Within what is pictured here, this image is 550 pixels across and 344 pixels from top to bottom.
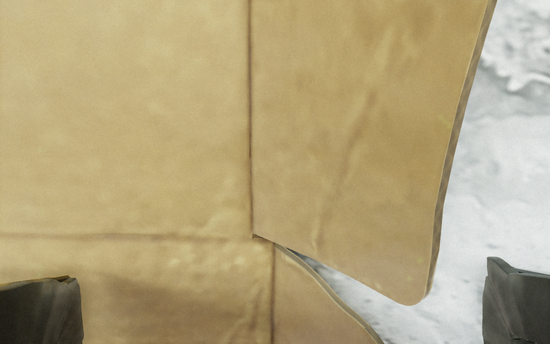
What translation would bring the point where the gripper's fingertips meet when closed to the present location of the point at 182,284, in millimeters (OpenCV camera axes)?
(-21, -1, 20)

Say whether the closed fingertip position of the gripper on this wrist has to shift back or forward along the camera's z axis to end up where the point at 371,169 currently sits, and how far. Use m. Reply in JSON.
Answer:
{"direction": "back", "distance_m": 0.036}

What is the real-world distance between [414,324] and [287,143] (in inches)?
2.79

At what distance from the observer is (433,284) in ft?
0.46

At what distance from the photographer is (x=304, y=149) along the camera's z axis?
9.5cm

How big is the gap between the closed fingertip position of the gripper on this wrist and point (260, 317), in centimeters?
2.6

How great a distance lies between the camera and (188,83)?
0.10m

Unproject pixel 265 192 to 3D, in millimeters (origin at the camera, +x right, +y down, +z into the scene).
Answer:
(-2, 4, 114)

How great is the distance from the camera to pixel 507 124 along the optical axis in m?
0.12

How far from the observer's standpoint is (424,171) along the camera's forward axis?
0.07m

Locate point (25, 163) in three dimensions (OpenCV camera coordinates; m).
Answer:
(-0.047, -0.002, 0.116)

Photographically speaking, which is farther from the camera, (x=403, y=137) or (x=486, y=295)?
(x=486, y=295)

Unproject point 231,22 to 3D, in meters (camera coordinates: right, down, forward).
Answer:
(-0.007, -0.024, 0.098)

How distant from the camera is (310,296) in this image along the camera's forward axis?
12.2 centimetres

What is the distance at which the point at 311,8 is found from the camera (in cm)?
8.1

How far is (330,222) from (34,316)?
4.7 centimetres

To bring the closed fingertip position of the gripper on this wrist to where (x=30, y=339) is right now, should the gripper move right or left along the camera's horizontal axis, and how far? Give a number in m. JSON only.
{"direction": "left", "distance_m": 0.037}

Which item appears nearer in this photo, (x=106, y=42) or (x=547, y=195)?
(x=106, y=42)

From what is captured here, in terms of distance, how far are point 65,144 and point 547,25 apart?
0.09m

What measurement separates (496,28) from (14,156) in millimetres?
89

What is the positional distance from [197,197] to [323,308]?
32 mm

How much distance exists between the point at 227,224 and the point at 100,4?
5.0 centimetres

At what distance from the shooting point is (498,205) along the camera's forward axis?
4.97 inches

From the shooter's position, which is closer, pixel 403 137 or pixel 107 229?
pixel 403 137

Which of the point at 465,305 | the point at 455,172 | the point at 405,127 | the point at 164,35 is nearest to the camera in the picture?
the point at 405,127

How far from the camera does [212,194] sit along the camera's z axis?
0.12m

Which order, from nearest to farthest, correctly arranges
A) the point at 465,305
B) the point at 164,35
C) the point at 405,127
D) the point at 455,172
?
the point at 405,127, the point at 164,35, the point at 455,172, the point at 465,305
